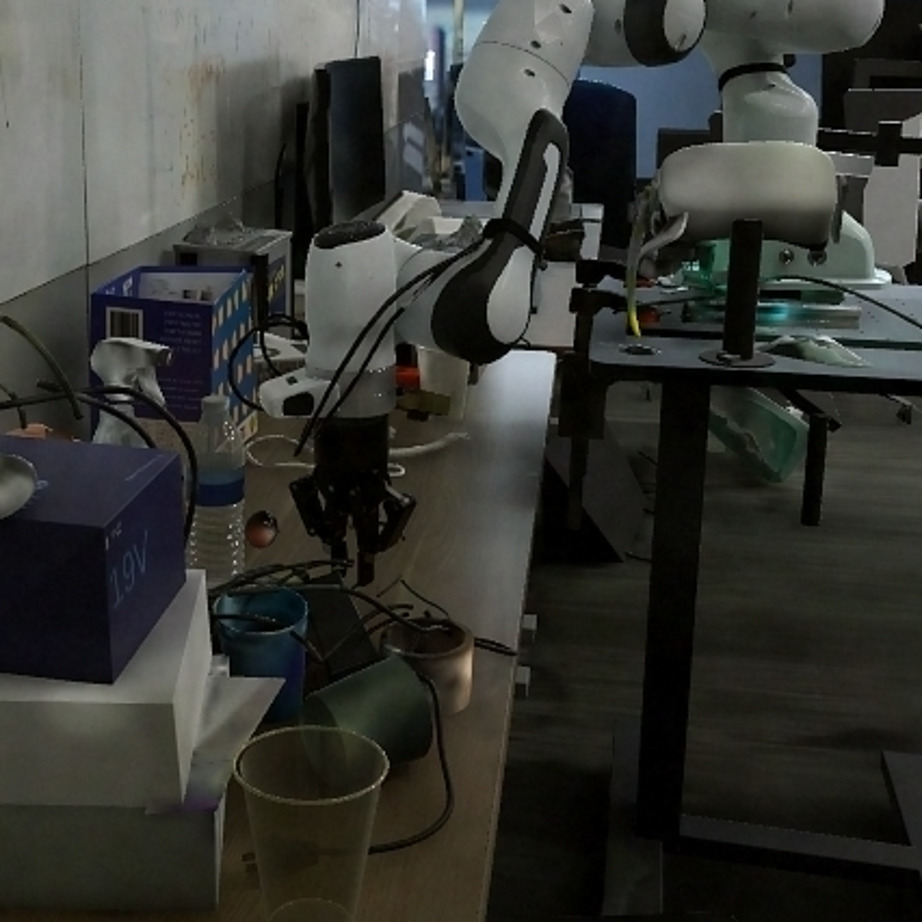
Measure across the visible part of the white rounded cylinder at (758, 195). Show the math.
Actual span ≈ 24.8 cm
Opposite edges: (627, 258), (832, 161)
Apparent span = sqrt((832 - 627)^2 + (258 - 161)^2) = 227 px
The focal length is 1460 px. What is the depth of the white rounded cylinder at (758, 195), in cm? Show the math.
Depth = focal length * actual span / apparent span = 1460 * 24.8 / 227 = 159.5 cm
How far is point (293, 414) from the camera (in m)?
1.39
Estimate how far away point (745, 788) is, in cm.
228.3
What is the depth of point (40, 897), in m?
0.95
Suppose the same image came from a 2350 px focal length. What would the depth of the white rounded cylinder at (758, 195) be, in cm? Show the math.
Depth = focal length * actual span / apparent span = 2350 * 24.8 / 227 = 256.7 cm
